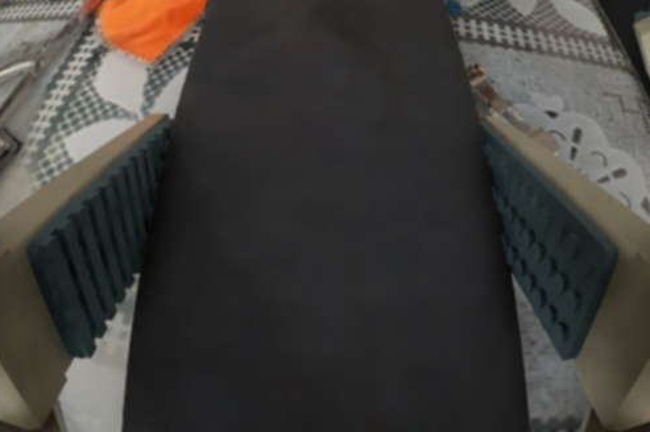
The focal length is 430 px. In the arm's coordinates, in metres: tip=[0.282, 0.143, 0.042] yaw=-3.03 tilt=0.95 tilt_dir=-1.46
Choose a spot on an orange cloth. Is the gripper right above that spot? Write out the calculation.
Orange cloth: pixel (129, 28)
Going straight down, the gripper lands at: (325, 200)
Error right in the picture ≈ -0.087 m
Error up in the picture ≈ 0.083 m
Picture right, in the arm's axes = (cos(yaw), sin(yaw)) = (cos(-3.03), sin(-3.03)) = (-0.994, -0.111)
Picture up, in the arm's axes = (-sin(yaw), cos(yaw)) = (0.111, -0.994)
Move = error right · picture right + error up · picture up = -0.087 · (-0.994, -0.111) + 0.083 · (0.111, -0.994) = (0.096, -0.073) m
New position = tip + move = (0.282, 0.143) + (0.096, -0.073) = (0.378, 0.070) m
Length of the move = √(0.096² + (-0.073)²) = 0.121 m
Lined up (within 0.02 m)? 0.121 ≥ 0.02, so no
